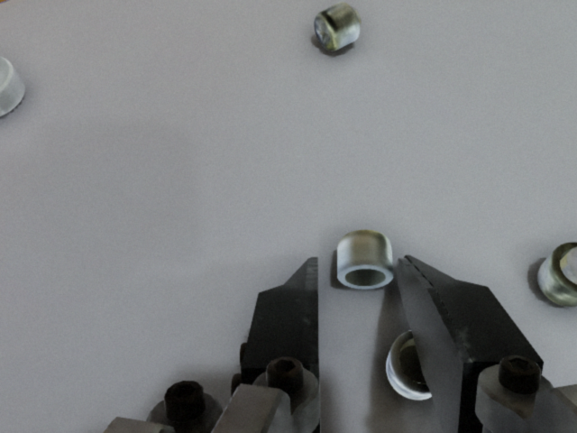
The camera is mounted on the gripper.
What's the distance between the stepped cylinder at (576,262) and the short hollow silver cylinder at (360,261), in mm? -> 54 millimetres
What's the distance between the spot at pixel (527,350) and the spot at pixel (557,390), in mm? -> 24 millimetres
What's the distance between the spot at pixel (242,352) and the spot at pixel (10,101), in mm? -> 139 millimetres
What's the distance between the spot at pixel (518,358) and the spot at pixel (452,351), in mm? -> 15 millimetres
